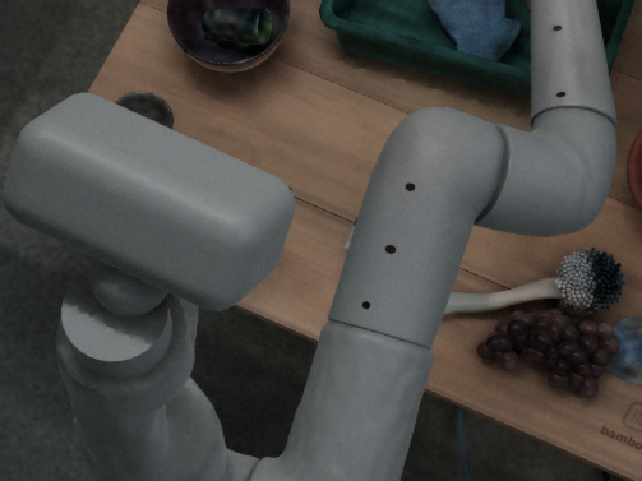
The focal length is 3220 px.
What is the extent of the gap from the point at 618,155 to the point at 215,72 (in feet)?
1.574

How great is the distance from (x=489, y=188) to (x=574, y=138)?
123 mm

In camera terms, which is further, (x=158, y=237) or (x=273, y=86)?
(x=273, y=86)

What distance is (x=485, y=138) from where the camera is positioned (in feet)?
10.510

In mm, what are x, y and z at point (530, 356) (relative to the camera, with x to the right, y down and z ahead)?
(233, 129, 3581)

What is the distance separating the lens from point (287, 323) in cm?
363.3

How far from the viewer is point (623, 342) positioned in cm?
358.9

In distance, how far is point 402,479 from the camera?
13.222 feet

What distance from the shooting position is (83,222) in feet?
8.858

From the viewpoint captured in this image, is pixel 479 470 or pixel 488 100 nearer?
pixel 488 100

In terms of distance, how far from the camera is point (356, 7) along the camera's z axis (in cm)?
377.3

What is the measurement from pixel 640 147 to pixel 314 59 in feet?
1.327

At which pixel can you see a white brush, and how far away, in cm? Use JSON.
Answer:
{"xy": [580, 297], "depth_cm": 358.8}

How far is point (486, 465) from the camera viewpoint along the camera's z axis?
4031 millimetres

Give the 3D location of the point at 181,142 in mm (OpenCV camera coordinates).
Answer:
(-119, -84, 2747)

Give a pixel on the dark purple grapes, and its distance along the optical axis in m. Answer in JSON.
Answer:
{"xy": [566, 350], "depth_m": 3.561}

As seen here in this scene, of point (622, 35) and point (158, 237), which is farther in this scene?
point (622, 35)

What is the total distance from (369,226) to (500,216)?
0.454 ft

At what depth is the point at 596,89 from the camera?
330.8 centimetres
